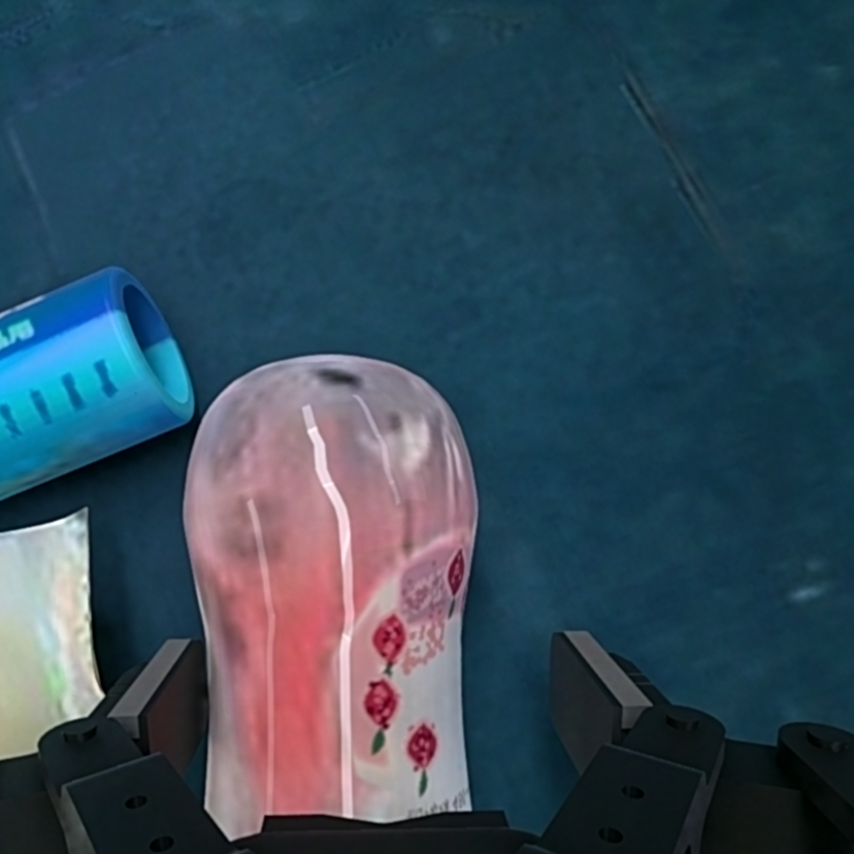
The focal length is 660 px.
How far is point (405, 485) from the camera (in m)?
0.131
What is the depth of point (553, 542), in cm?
18.5
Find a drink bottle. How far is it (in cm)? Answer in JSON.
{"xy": [321, 527], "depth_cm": 12.6}
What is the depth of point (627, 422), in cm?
18.7
